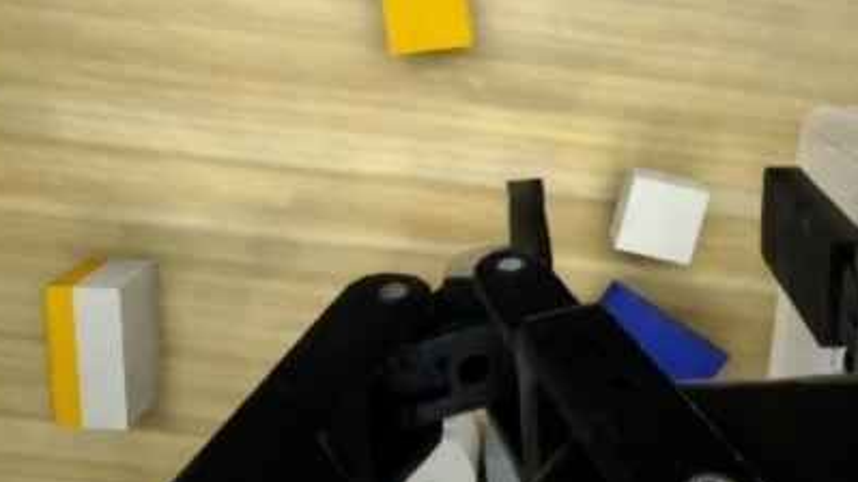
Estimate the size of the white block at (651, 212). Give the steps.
Real size ≈ 3.6 cm
Edge pixels: (617, 204), (700, 225)
Apparent size = √((700 - 617)² + (225 - 204)²) = 86 px
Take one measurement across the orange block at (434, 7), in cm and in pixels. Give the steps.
Real size ≈ 3.3 cm
Edge pixels: (385, 13), (468, 3)
Apparent size = √((468 - 385)² + (13 - 3)²) = 84 px
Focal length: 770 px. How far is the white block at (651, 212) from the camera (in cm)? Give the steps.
Depth = focal length × real size / apparent size = 770 × 3.6 / 86 = 32.2 cm
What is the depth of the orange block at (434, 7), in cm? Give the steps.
Depth = focal length × real size / apparent size = 770 × 3.3 / 84 = 30.2 cm
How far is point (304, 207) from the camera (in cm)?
34.2
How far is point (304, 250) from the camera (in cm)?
34.6
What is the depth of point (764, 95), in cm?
33.2
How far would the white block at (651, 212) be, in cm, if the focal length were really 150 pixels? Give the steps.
Depth = focal length × real size / apparent size = 150 × 3.6 / 86 = 6.3 cm
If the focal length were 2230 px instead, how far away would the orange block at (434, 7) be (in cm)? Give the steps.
Depth = focal length × real size / apparent size = 2230 × 3.3 / 84 = 87.6 cm
